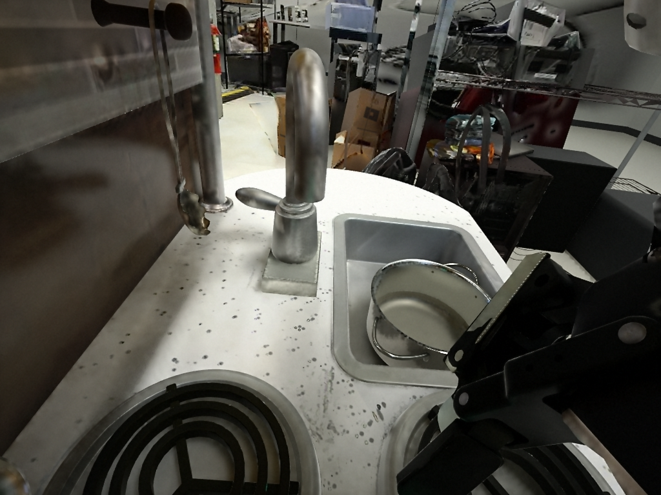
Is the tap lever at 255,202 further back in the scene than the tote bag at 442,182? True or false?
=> False
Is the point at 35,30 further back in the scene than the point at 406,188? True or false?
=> False
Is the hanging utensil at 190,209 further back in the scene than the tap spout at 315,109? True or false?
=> True
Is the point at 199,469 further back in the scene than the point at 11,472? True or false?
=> True
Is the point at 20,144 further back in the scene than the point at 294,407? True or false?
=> False
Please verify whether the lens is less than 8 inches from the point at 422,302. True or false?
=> False
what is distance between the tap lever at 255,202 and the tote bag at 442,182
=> distance from the tap lever at 255,202 to the tote bag at 442,182 is roughly 33.5 inches
